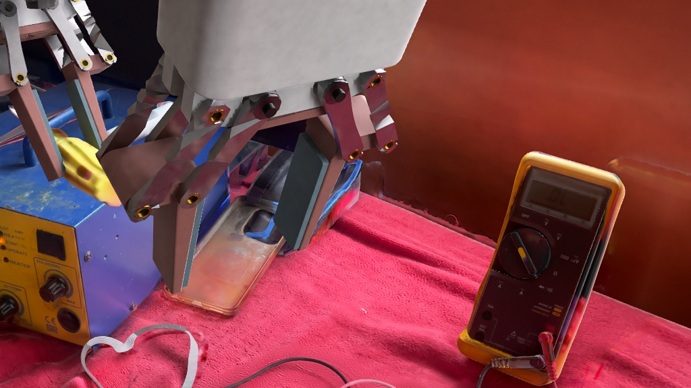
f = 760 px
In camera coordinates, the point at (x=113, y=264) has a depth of 62.2 cm.
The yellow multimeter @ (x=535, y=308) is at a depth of 62.1 cm.
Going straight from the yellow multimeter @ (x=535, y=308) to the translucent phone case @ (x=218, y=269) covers 30.5 cm.
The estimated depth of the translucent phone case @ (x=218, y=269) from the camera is 74.1 cm.
